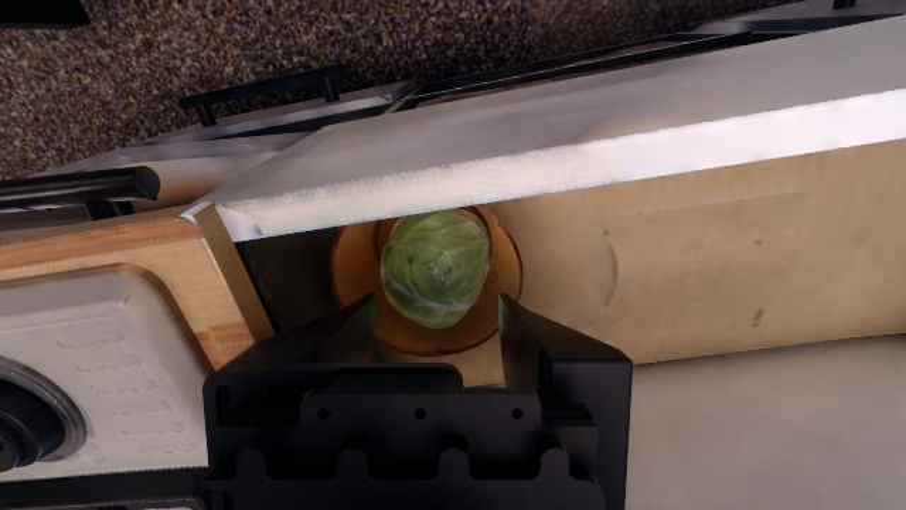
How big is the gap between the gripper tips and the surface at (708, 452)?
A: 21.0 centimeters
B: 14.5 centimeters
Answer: B
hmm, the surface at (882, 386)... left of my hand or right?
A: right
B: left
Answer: A
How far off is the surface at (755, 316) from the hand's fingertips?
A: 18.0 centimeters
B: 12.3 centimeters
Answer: A
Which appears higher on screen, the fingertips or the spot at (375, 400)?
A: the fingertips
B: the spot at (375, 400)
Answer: A
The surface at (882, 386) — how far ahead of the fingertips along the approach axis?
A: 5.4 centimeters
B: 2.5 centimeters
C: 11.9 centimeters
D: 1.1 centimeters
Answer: B
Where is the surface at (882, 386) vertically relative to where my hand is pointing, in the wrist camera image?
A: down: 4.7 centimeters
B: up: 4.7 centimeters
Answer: A
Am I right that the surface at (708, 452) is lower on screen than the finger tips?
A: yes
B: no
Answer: A
